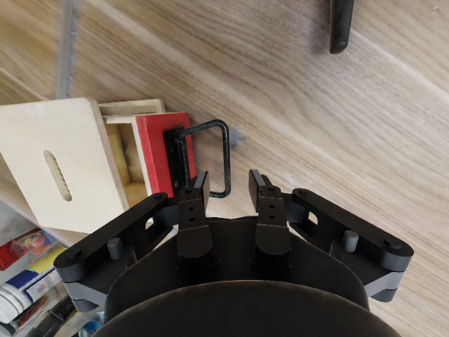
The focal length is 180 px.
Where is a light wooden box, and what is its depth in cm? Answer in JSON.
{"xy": [69, 146], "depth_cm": 17.1}
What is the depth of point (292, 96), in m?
0.207
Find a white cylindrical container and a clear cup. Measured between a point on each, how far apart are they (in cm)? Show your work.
White cylindrical container: at (29, 283), depth: about 56.1 cm
Clear cup: at (34, 242), depth: about 59.0 cm
Offset across the image: about 12.0 cm
Depth offset = 59.0 - 56.1 = 2.9 cm
Distance = sqrt(offset across the image^2 + depth offset^2) = sqrt(12.0^2 + 2.9^2) = 12.3 cm
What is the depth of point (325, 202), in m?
0.097
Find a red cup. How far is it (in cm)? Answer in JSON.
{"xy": [2, 259], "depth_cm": 56.7}
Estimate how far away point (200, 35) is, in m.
0.207
